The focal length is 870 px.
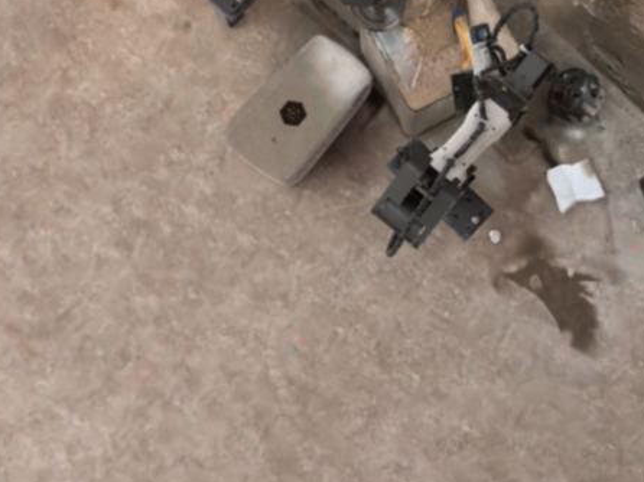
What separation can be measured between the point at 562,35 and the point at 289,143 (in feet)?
2.133

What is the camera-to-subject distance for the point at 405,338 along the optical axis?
188.5cm

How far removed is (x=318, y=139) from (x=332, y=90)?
0.353 feet

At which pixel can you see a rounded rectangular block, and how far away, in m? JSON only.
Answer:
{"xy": [303, 90], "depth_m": 1.838}

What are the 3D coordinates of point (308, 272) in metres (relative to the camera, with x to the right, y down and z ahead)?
(-0.030, 0.069, 1.911)

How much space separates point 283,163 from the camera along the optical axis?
1.829 meters

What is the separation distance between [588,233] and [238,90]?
32.81 inches

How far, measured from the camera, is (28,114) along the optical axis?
1.984 m

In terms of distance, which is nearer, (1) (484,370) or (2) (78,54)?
(1) (484,370)

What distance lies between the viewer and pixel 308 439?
188.0cm

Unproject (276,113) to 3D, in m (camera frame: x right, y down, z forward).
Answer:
(-0.095, -0.268, 1.838)

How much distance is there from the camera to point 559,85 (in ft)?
6.124

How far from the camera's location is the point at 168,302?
6.320 ft

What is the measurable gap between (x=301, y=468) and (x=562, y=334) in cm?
63.8

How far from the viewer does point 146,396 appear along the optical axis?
1.912 metres

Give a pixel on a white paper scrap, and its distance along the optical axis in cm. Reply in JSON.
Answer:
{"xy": [569, 192], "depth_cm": 188.5}

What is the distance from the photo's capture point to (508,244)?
1887 millimetres

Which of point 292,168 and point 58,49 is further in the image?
point 58,49
